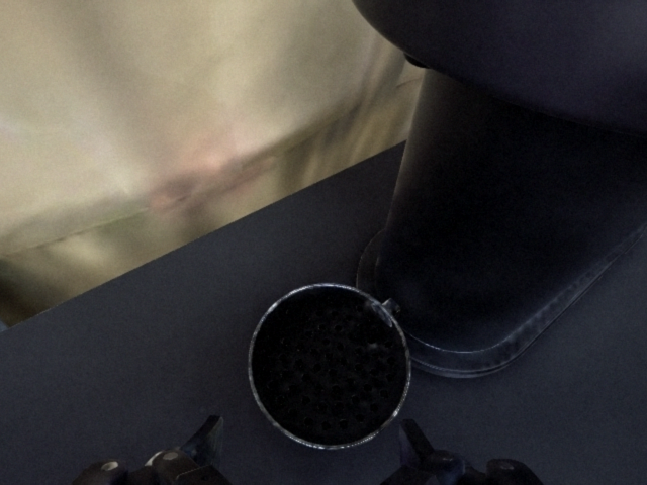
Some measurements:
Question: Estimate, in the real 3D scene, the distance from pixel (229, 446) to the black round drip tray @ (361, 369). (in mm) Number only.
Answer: 91

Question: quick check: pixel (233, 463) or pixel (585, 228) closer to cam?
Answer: pixel (585, 228)

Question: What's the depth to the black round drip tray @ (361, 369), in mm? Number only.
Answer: 199

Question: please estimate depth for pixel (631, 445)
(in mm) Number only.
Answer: 209

